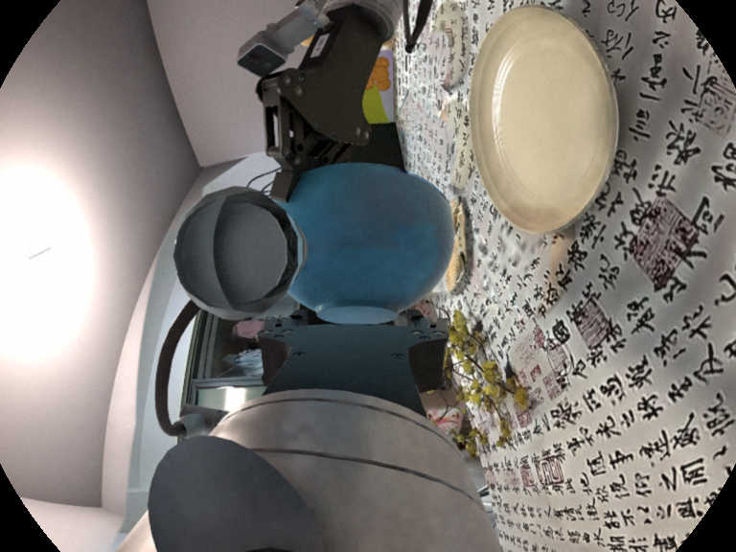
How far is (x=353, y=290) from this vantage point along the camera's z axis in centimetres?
17.0

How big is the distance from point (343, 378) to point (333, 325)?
61 millimetres

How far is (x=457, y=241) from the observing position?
41.5 cm

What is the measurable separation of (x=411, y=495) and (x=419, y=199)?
0.156 meters

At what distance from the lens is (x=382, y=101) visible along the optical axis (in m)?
0.682

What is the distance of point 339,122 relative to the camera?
0.166 metres

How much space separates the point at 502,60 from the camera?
0.668 ft

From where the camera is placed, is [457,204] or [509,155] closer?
[509,155]

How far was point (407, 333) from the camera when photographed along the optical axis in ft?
0.416

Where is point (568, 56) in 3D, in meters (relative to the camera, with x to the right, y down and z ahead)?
(0.150, -0.164, 0.129)

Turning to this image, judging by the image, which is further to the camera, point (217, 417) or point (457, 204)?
point (457, 204)

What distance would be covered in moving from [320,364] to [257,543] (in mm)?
79

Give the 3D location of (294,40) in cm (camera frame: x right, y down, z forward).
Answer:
(-7.0, -22.4, 20.0)

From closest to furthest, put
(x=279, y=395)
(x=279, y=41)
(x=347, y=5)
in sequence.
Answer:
1. (x=279, y=395)
2. (x=347, y=5)
3. (x=279, y=41)

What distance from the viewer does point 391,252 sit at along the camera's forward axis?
0.158m

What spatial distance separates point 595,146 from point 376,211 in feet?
0.542

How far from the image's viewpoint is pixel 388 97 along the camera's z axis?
675 millimetres
